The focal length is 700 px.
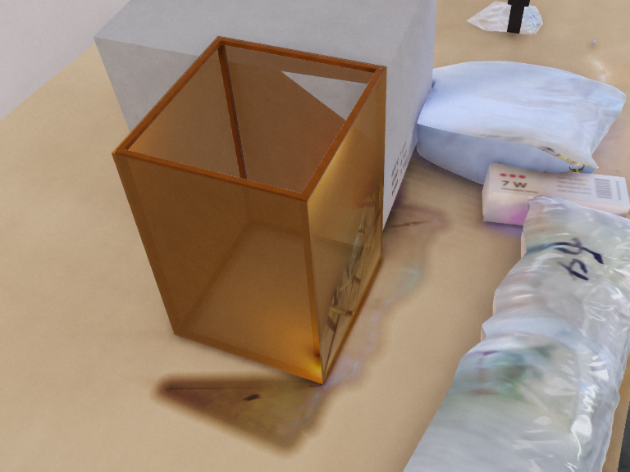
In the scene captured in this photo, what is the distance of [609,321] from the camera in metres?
0.516

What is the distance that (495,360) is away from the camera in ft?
1.610

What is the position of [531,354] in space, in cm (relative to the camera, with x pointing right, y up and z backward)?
(15.1, -8.3, -48.9)

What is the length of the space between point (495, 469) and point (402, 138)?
310mm

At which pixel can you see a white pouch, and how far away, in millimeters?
[514,118], 656 millimeters

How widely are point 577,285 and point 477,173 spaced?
18.5 cm

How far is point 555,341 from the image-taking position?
1.628ft

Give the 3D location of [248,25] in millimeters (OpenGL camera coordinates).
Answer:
(-55, 176, -585)

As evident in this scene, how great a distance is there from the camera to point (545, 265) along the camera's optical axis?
0.548 m

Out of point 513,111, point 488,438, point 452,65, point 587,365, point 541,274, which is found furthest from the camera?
point 452,65

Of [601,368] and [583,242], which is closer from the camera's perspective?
[601,368]

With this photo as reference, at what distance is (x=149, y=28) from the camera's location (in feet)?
1.966

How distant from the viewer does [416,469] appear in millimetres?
450

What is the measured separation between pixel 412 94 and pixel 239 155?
168mm

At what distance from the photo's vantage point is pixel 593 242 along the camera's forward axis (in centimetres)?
55.8

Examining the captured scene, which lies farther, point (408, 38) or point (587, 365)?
point (408, 38)

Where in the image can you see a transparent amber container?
(225, 241)

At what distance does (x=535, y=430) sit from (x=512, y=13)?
572 millimetres

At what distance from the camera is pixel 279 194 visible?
41.0 centimetres
